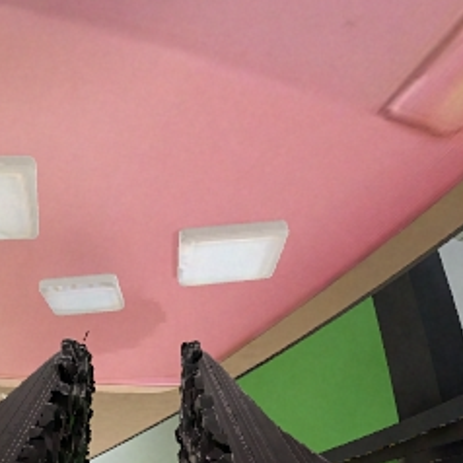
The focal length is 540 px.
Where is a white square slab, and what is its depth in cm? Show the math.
Location: (109, 294)
Edge pixels: (44, 297), (120, 291)
Size in the image = √((120 − 44)² + (297 − 291)²) = 76 px
Real size ≈ 1.2 cm
Depth = focal length × real size / size in the image = 540 × 1.2 / 76 = 8.5 cm
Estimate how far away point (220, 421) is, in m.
0.061
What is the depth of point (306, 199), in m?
0.073
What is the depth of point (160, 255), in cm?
8.2
